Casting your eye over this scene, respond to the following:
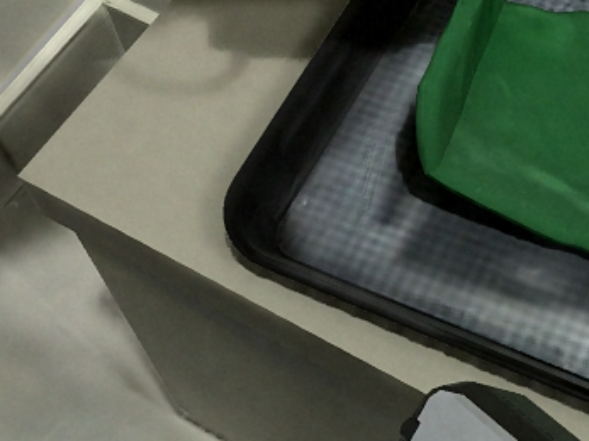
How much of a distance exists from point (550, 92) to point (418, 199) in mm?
70

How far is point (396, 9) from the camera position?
1.590 ft

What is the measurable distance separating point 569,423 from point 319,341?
0.323ft

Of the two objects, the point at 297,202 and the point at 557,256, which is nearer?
the point at 557,256

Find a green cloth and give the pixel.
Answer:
(584, 129)

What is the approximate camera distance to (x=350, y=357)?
40.8cm

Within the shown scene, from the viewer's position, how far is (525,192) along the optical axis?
40.3 centimetres

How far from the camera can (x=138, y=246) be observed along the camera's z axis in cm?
45.2

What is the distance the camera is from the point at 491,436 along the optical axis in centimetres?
16.1

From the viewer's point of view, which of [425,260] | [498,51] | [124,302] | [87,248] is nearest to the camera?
[425,260]

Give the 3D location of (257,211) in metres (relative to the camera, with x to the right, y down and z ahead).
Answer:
(-0.015, -0.004, 0.430)

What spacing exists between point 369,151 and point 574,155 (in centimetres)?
8.4

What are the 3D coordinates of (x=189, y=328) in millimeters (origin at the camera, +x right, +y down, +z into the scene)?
(-54, 55, 542)

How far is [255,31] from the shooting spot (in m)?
0.50

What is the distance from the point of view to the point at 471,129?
1.356ft

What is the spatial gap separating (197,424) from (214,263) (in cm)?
39.8

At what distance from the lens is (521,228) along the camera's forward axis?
42.0 centimetres

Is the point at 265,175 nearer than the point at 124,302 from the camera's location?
Yes
